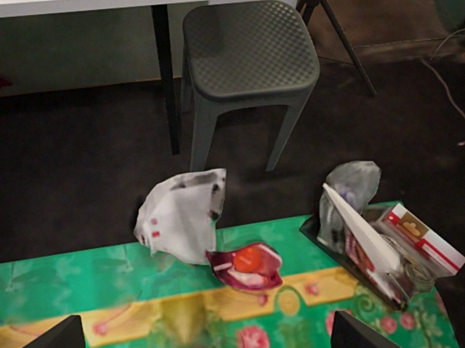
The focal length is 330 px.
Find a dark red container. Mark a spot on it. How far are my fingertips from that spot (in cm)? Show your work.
Where the fingertips would meet: pixel (208, 328), depth ~ 10.3 cm
Dark red container: pixel (260, 274), depth ~ 89.8 cm
Ahead = object depth - fingertip depth = 89.8 - 10.3 = 79.5 cm
Right of the fingertips ~ 13.3 cm
Down from the fingertips ~ 22.3 cm
Distance = sqrt(ahead**2 + right**2 + down**2) = sqrt(79.5**2 + 13.3**2 + 22.3**2) = 83.6 cm
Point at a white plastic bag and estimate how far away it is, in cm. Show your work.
Location: (175, 203)
Edge pixels: (172, 253), (185, 173)
Apparent span = sqrt((185 - 172)**2 + (253 - 173)**2) = 81 px
True span ~ 22.1 cm
Depth = focal length * true span / apparent span = 330 * 22.1 / 81 = 90.0 cm
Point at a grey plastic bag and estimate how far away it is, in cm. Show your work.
Location: (363, 178)
Edge pixels: (342, 197), (374, 162)
Apparent span = sqrt((374 - 342)**2 + (197 - 162)**2) = 47 px
True span ~ 13.0 cm
Depth = focal length * true span / apparent span = 330 * 13.0 / 47 = 91.3 cm
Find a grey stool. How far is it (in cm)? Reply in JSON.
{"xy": [215, 42], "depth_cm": 69.2}
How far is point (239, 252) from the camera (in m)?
0.88
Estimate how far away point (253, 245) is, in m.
0.89
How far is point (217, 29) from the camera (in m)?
0.71
